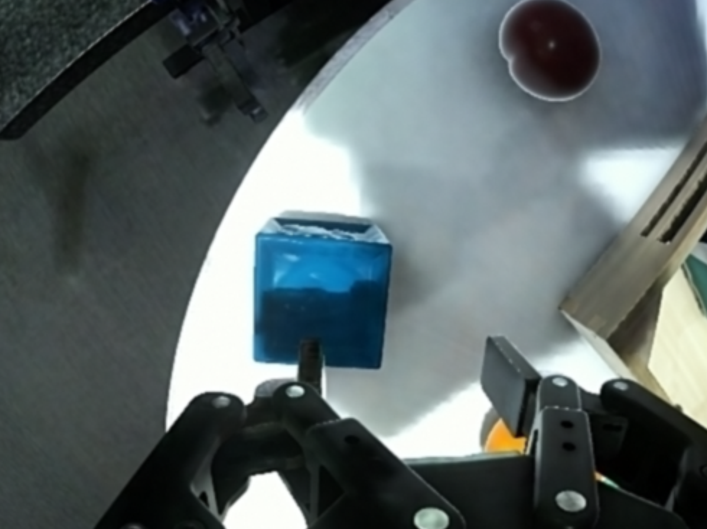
The hand is nearer to either the dark red plum or the blue block at (316, 268), and that one is the blue block.
Using the gripper's own axes, the move from the fingertips to the spot at pixel (436, 382) is 36 mm right, 53 mm down and 76 mm forward.
The estimated depth of the spot at pixel (491, 320) from the camera is 249 mm.
The lateral correction needed for the spot at pixel (566, 166) is to the right.
In this image, the depth of the spot at pixel (566, 166) is roughly 232 mm.
